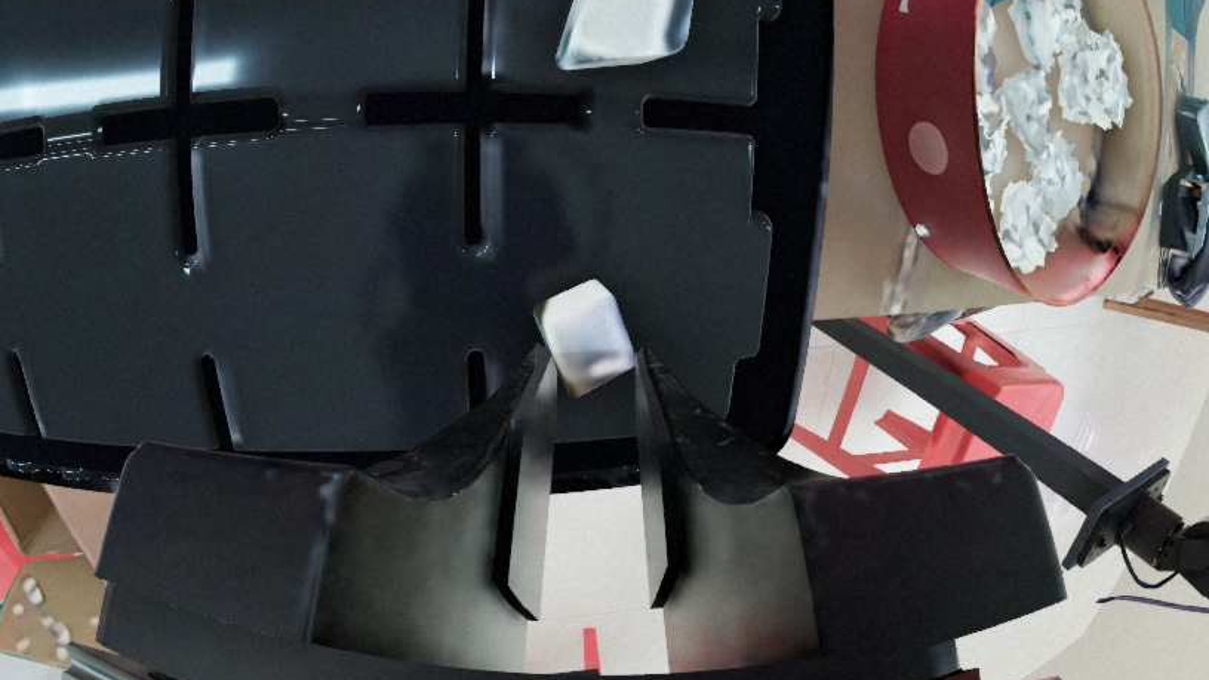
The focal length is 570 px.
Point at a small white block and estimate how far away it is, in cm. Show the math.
Location: (584, 332)
Edges: (566, 290), (605, 382)
Size in the image = sqrt((605 - 566)^2 + (382 - 290)^2) = 100 px
Real size: about 2.5 cm
Depth = focal length * real size / size in the image = 570 * 2.5 / 100 = 14.2 cm
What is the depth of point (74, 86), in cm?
10.6
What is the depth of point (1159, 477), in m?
0.385
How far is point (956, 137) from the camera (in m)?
0.257
